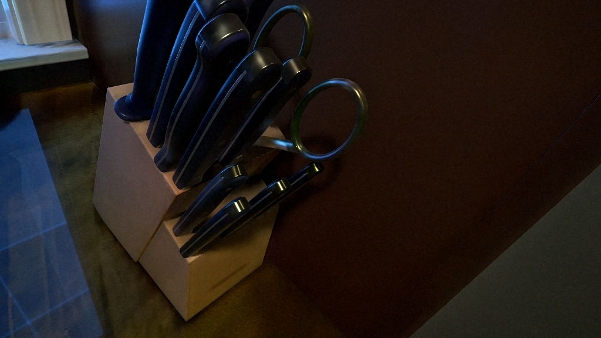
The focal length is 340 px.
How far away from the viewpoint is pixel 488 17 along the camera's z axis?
0.584ft

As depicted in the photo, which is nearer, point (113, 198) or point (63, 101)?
point (113, 198)

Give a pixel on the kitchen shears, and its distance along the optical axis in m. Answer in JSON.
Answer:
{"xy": [355, 134], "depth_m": 0.198}

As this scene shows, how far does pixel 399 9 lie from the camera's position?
0.676 ft

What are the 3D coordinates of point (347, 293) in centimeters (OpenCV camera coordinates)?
(4.7, 12.6, 34.4)

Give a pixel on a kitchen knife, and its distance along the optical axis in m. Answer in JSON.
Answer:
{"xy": [249, 78], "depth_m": 0.143}

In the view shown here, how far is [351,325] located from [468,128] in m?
0.249

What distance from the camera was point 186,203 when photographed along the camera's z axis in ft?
0.868

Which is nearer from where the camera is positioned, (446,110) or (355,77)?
(446,110)

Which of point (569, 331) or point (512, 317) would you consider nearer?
point (569, 331)

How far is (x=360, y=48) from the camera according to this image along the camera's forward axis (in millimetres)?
233

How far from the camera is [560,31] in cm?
16.1

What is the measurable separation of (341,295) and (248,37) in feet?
0.936

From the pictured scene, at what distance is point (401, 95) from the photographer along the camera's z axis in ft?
0.742

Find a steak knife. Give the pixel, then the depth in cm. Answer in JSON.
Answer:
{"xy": [232, 216], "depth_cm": 19.4}

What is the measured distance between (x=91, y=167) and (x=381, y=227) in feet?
1.290

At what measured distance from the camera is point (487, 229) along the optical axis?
22.0cm

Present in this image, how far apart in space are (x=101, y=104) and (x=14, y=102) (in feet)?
0.375

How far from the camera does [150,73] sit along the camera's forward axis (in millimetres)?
202

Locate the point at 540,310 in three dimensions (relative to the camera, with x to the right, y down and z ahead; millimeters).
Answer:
(173, 102, 246)
